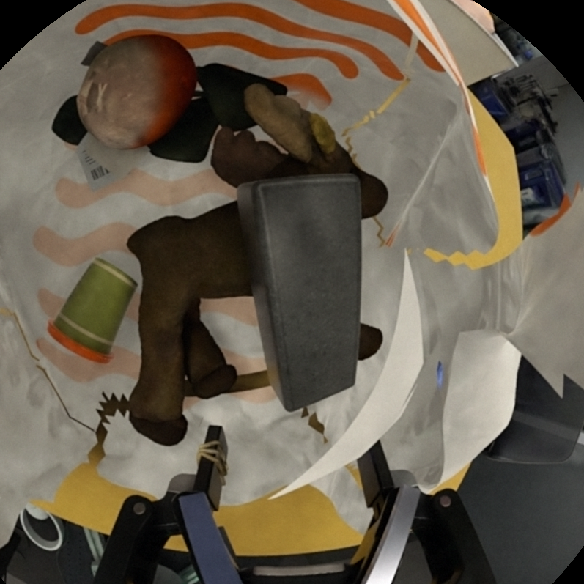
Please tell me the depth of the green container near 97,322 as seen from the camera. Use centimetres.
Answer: 12
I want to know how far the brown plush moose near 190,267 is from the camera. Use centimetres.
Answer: 12
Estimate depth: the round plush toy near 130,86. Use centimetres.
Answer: 8
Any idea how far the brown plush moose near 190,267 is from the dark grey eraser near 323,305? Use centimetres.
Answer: 7
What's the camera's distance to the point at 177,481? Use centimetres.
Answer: 8
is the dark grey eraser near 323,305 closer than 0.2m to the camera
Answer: Yes
